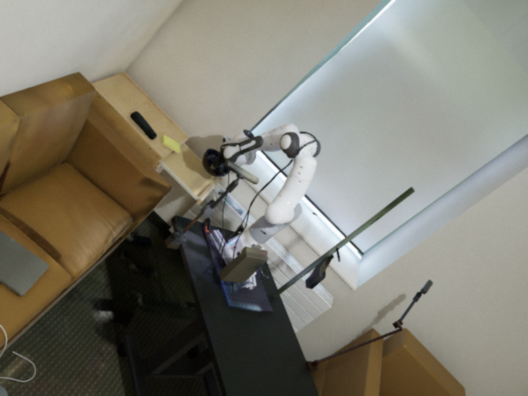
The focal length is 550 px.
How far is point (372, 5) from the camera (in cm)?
288.1
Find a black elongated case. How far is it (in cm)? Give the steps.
Position in the image: (139, 119)
Edge pixels: (132, 112), (155, 138)
Size in the image = sqrt((155 - 132)^2 + (138 - 112)^2) = 35 px
Real size ≈ 18.1 cm
Distance from the camera = focal length * real size / size in the image = 550 * 18.1 / 35 = 284.4 cm
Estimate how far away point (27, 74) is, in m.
2.19
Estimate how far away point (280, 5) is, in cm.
299.3
